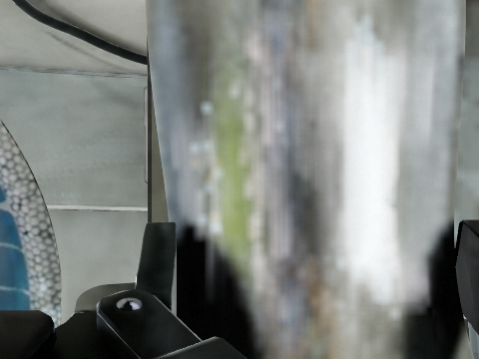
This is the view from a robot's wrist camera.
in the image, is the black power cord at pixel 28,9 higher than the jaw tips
yes
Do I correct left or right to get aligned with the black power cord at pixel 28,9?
left
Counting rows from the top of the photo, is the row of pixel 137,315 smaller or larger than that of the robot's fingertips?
larger
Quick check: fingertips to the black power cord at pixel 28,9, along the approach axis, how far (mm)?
roughly 247 millimetres
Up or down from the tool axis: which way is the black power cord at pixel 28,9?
up
